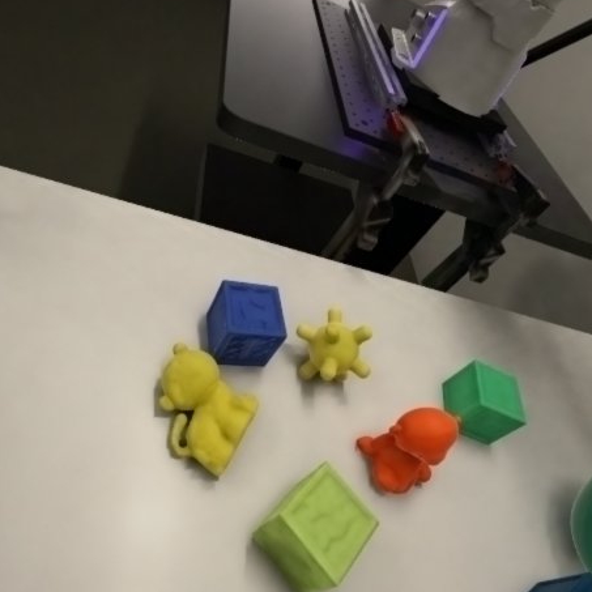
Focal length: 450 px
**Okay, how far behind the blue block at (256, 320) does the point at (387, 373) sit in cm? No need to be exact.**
10 cm.

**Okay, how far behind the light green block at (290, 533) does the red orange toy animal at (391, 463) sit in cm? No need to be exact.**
10 cm.

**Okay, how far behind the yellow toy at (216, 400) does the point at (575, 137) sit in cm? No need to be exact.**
85 cm.

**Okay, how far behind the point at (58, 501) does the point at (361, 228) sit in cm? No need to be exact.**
26 cm.

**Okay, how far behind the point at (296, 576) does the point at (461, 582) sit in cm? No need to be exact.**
7 cm.

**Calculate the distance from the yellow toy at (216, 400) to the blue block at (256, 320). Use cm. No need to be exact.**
7 cm.

